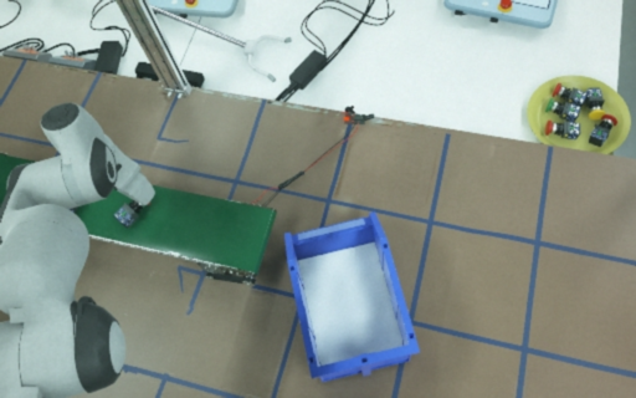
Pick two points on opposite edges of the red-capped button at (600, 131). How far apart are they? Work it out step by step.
Physical span ~ 8.5 cm
Edges: (592, 144), (611, 115)
Span in pixels = sqrt((611 - 592)**2 + (144 - 115)**2) = 35 px
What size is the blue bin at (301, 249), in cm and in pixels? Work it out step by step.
Physical span ~ 32.8 cm
Edges: (332, 225), (368, 375)
Span in pixels = sqrt((368 - 332)**2 + (375 - 225)**2) = 154 px
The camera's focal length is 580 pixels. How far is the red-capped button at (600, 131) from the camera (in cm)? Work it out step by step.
Distance = focal length * physical span / span in pixels = 580 * 8.5 / 35 = 140.9 cm
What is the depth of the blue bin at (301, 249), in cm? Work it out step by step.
Distance = focal length * physical span / span in pixels = 580 * 32.8 / 154 = 123.5 cm
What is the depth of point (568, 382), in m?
1.168
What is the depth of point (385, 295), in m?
1.253
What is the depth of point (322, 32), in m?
1.716
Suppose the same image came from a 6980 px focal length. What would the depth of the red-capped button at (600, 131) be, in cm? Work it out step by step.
Distance = focal length * physical span / span in pixels = 6980 * 8.5 / 35 = 1695.1 cm
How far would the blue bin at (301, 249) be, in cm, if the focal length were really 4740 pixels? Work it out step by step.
Distance = focal length * physical span / span in pixels = 4740 * 32.8 / 154 = 1009.6 cm
